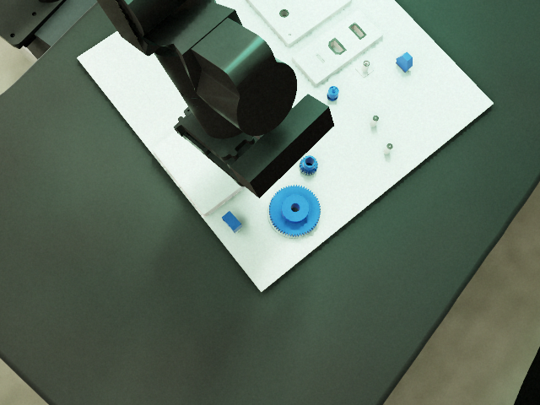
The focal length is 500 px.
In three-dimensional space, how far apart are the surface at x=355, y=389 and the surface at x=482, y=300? 89.2 cm.
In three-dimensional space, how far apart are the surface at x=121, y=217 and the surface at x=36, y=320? 14.9 cm.
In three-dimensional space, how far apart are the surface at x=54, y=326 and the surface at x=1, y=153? 22.6 cm.
